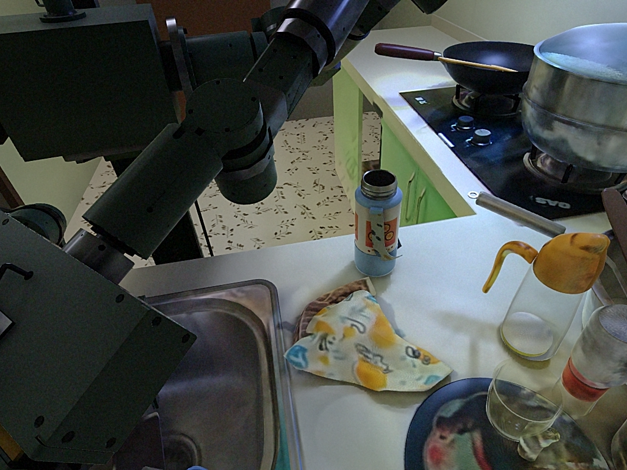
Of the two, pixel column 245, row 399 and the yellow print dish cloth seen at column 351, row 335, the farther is pixel column 245, row 399.
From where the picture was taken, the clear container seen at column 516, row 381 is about 0.45 meters away.
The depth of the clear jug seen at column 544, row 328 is 0.46 meters.
